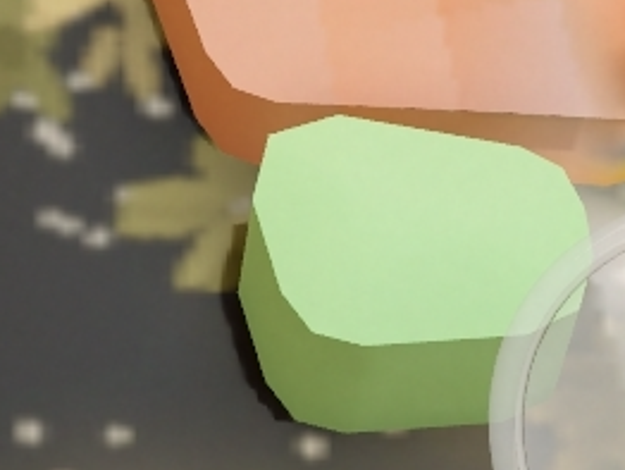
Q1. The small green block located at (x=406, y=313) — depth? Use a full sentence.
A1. The depth of the small green block located at (x=406, y=313) is 649 millimeters.

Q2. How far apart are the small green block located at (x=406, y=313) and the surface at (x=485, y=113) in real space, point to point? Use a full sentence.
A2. Between the small green block located at (x=406, y=313) and the surface at (x=485, y=113), the distance is 39 millimeters.

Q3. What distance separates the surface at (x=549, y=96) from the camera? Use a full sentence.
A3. The distance between the lens and the surface at (x=549, y=96) is 676 millimeters.

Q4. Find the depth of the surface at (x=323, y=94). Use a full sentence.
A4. Judging by eye, the surface at (x=323, y=94) is 674 millimeters from the camera.

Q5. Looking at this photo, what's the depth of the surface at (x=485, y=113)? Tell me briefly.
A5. The scene depth at the surface at (x=485, y=113) is 675 millimeters.

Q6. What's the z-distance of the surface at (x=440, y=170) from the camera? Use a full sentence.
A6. The surface at (x=440, y=170) lies at roughly 657 millimeters from the camera.

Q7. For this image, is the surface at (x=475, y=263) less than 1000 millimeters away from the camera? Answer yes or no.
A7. Yes

